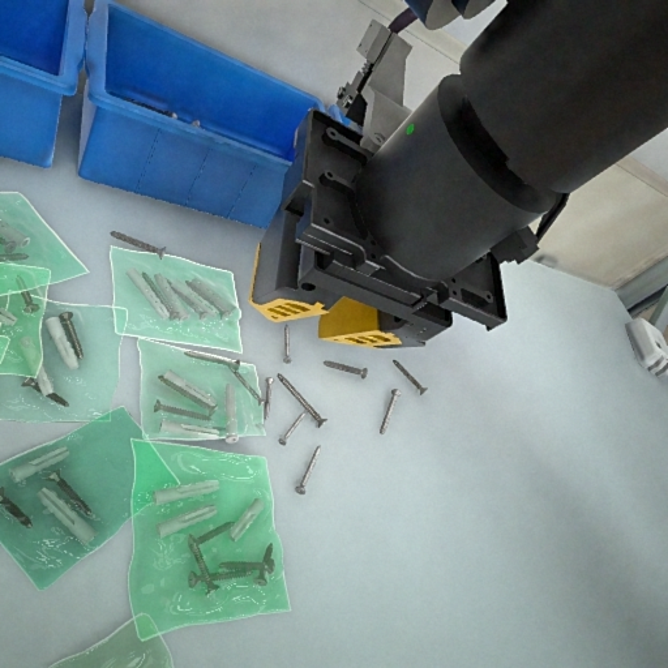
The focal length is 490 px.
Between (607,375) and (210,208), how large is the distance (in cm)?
42.5

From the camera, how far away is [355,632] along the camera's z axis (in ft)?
0.69

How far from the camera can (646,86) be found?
0.382 feet

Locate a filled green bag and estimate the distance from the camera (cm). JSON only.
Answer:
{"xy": [223, 509], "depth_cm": 19.9}

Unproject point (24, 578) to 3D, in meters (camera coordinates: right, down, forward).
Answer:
(-0.103, 0.081, 0.161)

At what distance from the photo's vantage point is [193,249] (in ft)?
0.93

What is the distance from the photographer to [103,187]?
27.3cm

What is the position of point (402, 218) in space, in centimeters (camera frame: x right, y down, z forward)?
(2.4, -4.0, 16.8)

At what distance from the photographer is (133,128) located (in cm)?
24.6

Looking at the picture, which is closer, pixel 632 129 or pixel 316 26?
pixel 632 129

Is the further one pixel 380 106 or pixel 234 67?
pixel 234 67

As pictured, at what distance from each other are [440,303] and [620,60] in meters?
0.10

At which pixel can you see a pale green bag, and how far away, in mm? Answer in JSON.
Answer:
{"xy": [189, 393], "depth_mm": 220}

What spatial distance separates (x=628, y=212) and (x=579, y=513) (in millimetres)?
366

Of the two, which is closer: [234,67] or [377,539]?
[377,539]

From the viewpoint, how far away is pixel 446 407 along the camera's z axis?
330 mm

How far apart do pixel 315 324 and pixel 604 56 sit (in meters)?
0.21

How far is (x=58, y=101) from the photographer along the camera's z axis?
0.23 m

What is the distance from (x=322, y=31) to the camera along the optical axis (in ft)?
1.04

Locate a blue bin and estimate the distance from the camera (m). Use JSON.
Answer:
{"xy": [215, 178], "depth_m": 0.283}

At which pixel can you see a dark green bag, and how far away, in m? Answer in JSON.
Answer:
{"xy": [82, 512], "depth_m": 0.175}
